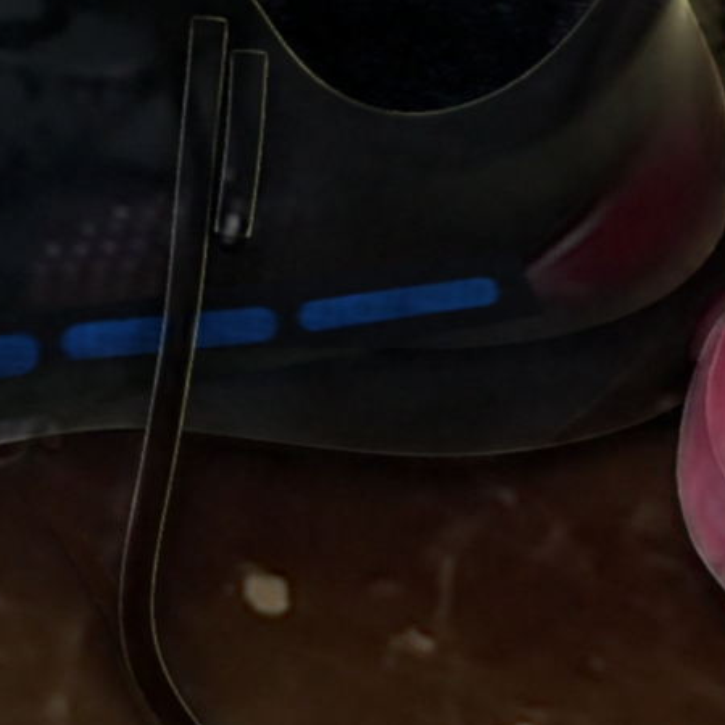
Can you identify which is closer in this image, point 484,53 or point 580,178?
point 580,178

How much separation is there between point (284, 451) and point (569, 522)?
0.163ft

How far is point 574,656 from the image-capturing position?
0.569 metres

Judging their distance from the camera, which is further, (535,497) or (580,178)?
(535,497)

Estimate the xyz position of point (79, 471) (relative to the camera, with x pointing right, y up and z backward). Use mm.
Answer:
(-47, -18, -585)

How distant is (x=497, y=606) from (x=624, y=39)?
0.332 ft

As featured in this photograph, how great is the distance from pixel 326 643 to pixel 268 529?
2.5 centimetres

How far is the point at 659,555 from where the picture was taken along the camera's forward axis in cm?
58.5

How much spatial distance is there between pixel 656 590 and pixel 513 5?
0.340 ft

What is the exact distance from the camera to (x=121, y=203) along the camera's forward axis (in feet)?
1.779

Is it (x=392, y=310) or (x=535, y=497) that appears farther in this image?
(x=535, y=497)

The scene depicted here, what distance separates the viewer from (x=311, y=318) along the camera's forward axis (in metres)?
0.554

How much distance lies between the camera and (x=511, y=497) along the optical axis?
591 mm

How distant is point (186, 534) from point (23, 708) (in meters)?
0.045

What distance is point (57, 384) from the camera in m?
0.562

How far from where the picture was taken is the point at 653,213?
565 millimetres

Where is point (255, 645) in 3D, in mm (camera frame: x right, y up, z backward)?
(-17, -46, -564)

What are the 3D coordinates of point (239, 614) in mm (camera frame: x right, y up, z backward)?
(-20, -41, -568)

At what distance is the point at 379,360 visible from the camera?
561 mm

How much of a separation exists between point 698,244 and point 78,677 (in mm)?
125

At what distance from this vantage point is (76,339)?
21.83 inches
